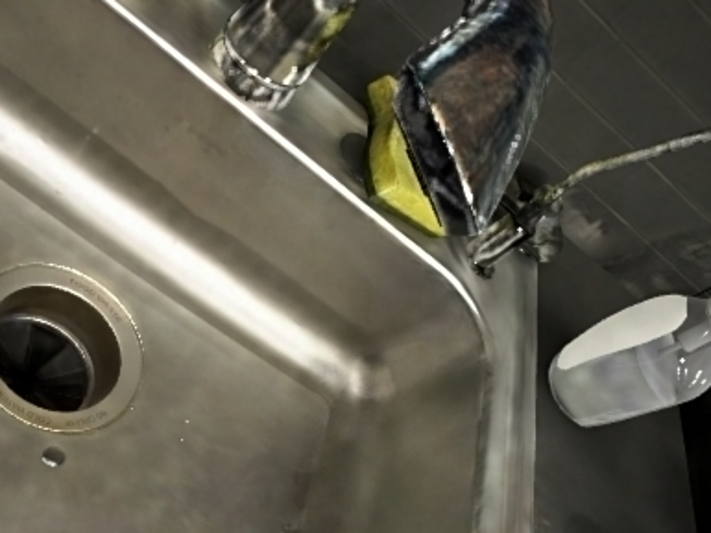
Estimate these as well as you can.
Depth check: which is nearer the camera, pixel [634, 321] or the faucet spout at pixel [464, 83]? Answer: the faucet spout at pixel [464, 83]
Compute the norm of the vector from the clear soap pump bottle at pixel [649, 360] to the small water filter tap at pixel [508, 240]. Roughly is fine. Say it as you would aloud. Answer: twelve centimetres
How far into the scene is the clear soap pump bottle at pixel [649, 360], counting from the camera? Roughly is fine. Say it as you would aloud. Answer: fifty-two centimetres
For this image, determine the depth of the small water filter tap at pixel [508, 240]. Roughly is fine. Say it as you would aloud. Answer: fifty-seven centimetres
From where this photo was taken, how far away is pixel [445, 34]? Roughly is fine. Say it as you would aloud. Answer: twenty-six centimetres
